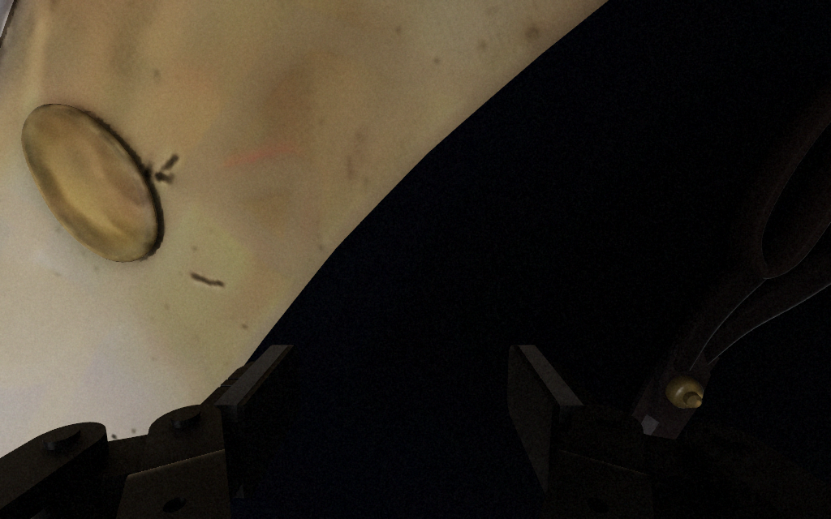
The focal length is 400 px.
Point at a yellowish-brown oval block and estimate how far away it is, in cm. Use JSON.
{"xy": [126, 224], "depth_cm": 18.4}
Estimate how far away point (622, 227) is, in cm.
18.6
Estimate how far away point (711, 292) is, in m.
0.180
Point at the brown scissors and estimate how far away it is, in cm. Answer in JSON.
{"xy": [695, 347], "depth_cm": 18.3}
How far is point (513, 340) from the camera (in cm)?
20.0
